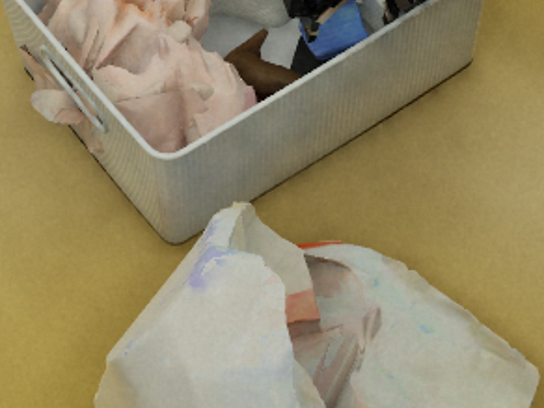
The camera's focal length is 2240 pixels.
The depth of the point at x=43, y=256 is 2.0 m.
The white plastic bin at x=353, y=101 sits 2.0 m from the camera.
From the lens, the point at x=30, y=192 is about 2.0 m away.
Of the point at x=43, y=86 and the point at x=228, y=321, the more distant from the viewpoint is the point at x=43, y=86.
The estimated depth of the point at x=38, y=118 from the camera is 2.1 m.
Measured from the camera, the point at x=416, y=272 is 1.9 m away.
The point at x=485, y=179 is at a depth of 2.1 m.
